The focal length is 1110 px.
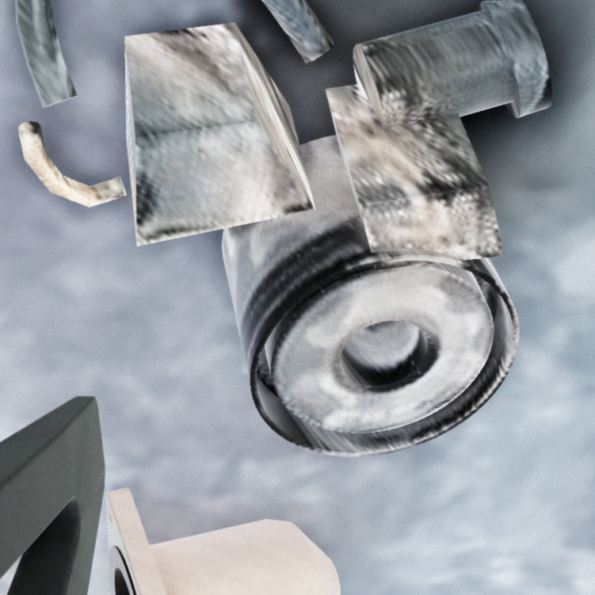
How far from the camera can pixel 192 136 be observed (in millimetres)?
154

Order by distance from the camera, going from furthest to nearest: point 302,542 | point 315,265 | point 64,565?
point 302,542
point 315,265
point 64,565

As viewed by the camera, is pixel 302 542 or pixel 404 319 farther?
pixel 302 542

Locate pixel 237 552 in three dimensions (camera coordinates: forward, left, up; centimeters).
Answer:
(22.1, 1.2, -5.0)

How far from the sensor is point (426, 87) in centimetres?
16.3

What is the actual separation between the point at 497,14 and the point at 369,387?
0.202 feet

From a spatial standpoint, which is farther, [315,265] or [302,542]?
[302,542]

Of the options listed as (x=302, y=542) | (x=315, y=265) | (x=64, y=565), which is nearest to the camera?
(x=64, y=565)

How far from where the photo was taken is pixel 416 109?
164 mm

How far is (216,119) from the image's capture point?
155 mm

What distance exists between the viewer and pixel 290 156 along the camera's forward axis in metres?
0.161

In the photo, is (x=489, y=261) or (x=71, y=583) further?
(x=489, y=261)

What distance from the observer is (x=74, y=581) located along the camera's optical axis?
141 mm

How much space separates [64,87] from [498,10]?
65mm

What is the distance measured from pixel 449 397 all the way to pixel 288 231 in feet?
0.131

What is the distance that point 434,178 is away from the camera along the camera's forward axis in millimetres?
158

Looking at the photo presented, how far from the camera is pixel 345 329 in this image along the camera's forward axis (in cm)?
16.9

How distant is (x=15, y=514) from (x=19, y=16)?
7.3 cm

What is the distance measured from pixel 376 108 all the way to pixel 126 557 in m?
0.101

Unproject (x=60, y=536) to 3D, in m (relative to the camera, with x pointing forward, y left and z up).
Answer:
(0.142, 0.029, -0.030)

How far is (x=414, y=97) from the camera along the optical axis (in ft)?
0.535

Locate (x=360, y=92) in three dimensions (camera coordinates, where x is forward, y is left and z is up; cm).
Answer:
(17.2, -1.0, 3.2)
